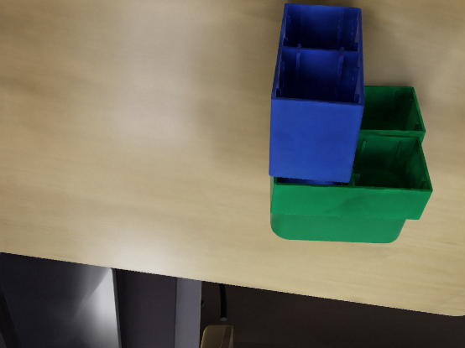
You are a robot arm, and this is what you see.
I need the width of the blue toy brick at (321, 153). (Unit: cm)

The span of the blue toy brick at (321, 153) from edge to edge is 3.1 cm.

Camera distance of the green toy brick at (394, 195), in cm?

The green toy brick at (394, 195) sits 21.6 cm from the camera.

